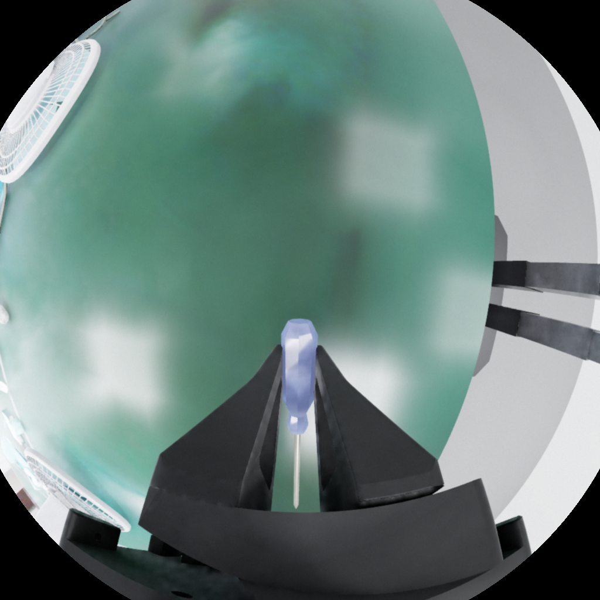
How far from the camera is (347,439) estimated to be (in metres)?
0.046

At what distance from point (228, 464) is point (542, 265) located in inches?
19.55

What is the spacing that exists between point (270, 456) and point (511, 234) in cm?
142.3

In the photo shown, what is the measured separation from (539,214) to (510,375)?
39.19 inches

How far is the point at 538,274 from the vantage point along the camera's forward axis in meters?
0.266

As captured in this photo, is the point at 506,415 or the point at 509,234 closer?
the point at 509,234

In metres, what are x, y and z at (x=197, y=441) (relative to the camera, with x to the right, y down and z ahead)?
(-0.022, 0.031, 0.042)

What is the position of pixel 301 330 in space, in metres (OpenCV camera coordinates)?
(0.001, 0.012, 0.096)

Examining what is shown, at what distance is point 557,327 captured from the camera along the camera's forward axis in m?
0.215

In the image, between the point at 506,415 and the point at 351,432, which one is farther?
the point at 506,415

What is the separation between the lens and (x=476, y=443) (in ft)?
3.313

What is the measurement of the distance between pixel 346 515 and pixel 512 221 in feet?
4.795

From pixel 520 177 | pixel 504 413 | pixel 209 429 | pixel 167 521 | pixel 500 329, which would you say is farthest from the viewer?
pixel 504 413

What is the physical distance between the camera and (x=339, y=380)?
0.073 meters

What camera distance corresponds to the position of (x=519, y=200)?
2.740ft

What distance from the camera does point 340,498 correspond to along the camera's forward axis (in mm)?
43

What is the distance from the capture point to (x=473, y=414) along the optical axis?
0.978 meters
